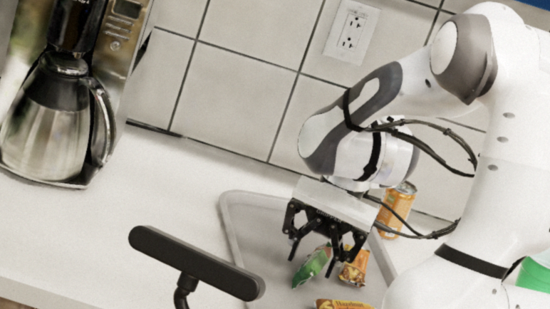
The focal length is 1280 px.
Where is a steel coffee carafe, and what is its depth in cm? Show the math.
Location: (28, 132)
Opposite edges: (7, 110), (116, 139)
Size in pixels = sqrt((116 - 7)**2 + (139 - 110)**2) = 113 px
Real size ~ 19.3 cm
Distance = focal length * real size / size in pixels = 1280 * 19.3 / 113 = 218.6 cm
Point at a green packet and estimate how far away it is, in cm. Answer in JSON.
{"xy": [303, 275], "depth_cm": 210.0}
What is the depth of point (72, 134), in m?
2.143
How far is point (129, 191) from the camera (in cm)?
224.2
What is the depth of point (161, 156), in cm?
239.2
